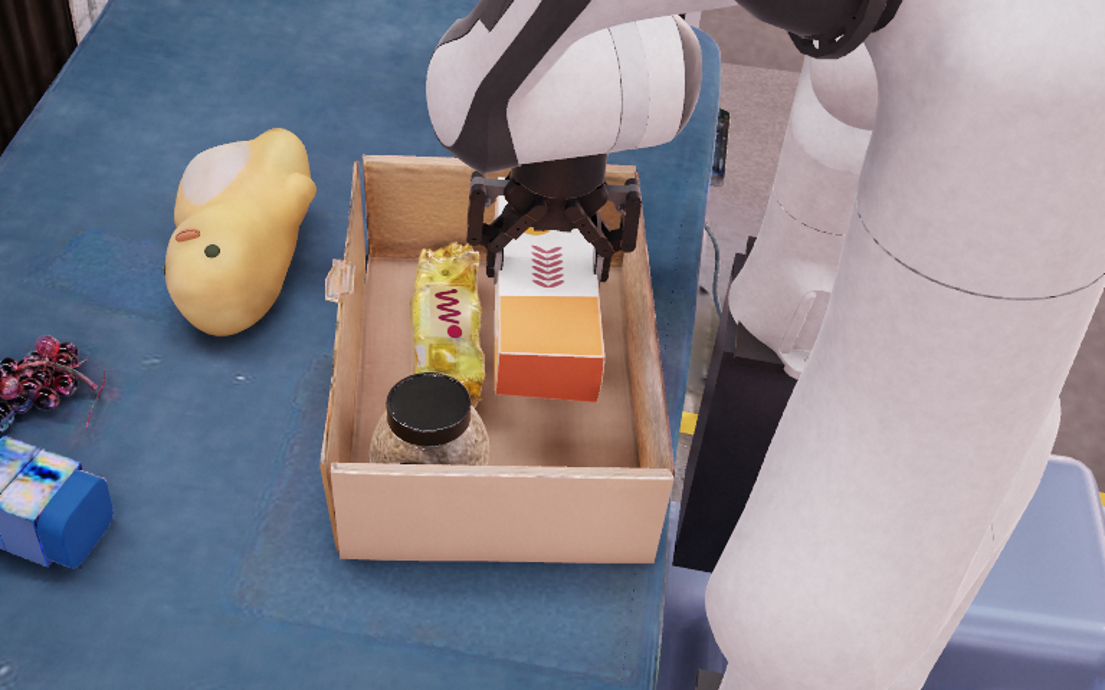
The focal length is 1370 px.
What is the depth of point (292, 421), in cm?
116.1
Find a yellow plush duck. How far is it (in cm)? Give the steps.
Position in the image: (245, 256)
Opposite edges: (175, 206), (294, 249)
Size in the image = √((294 − 175)² + (249 − 206)²) = 127 px
Real size ≈ 11.3 cm
Depth = focal length × real size / size in the image = 1370 × 11.3 / 127 = 121.9 cm
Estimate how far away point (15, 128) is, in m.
1.863
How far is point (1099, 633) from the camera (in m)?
1.040
